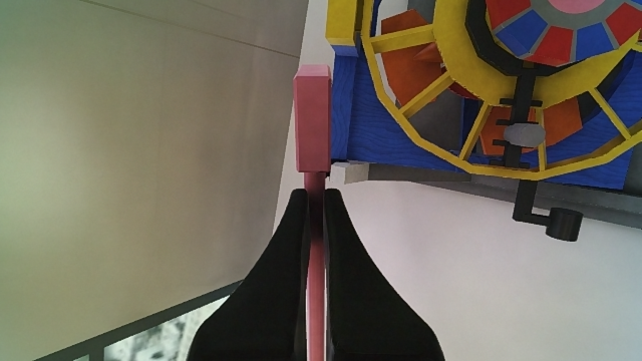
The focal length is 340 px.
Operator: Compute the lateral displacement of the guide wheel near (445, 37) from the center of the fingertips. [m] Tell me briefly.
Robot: Should be 0.088 metres to the right.
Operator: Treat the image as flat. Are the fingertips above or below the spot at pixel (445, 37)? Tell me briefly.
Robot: In the image, the fingertips are below the spot at pixel (445, 37).
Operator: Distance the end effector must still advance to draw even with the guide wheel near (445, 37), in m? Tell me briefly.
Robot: 0.144 metres or so.
